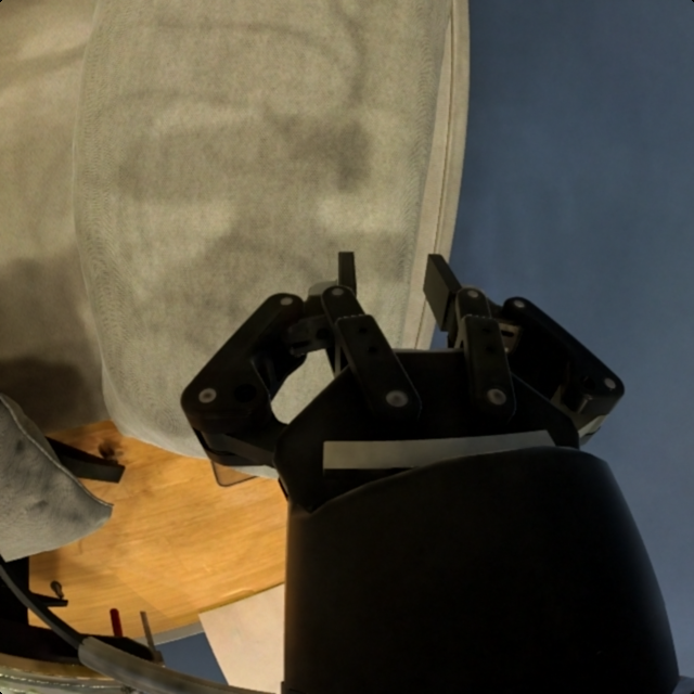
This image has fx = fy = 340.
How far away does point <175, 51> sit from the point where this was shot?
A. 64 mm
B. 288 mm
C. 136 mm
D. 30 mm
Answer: C
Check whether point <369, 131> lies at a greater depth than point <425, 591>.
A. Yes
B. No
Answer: A
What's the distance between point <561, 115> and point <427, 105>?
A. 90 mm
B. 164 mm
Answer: B
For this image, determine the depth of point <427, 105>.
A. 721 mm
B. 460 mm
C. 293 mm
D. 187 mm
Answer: D
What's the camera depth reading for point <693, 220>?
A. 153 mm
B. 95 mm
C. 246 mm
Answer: A
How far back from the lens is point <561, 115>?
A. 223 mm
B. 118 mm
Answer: A
